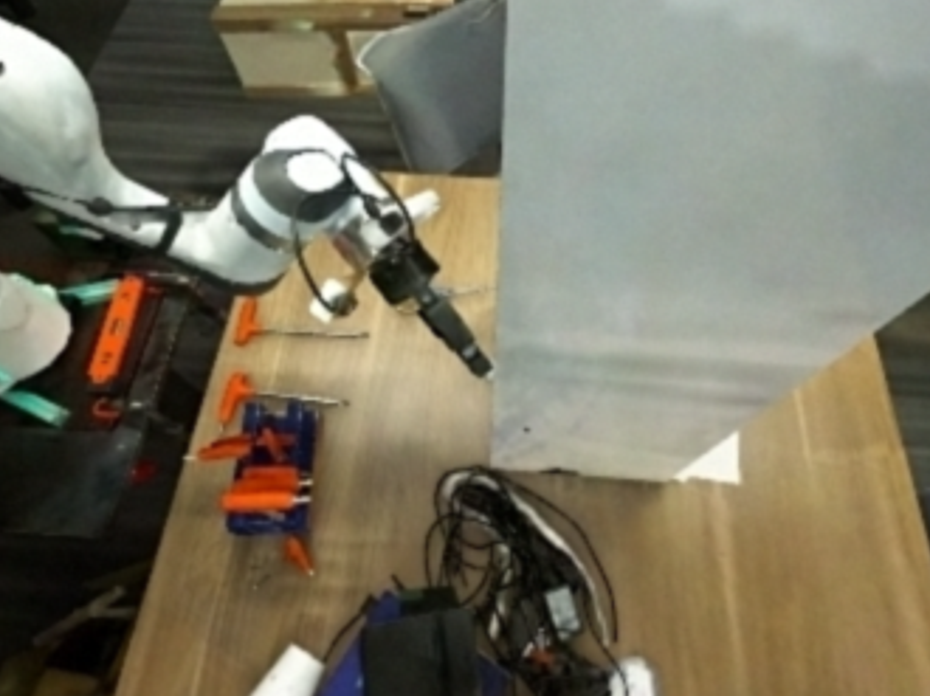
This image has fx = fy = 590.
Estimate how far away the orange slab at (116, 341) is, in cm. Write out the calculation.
Physical span ≈ 22.5 cm
Endpoints: (98, 396), (140, 271)
Span in pixels = sqrt((140 - 98)^2 + (396 - 271)^2) = 132 px
Depth = focal length * physical span / span in pixels = 590 * 22.5 / 132 = 100.6 cm
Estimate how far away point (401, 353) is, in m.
1.095
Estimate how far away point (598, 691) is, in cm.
83.1
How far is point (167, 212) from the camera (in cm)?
59.0
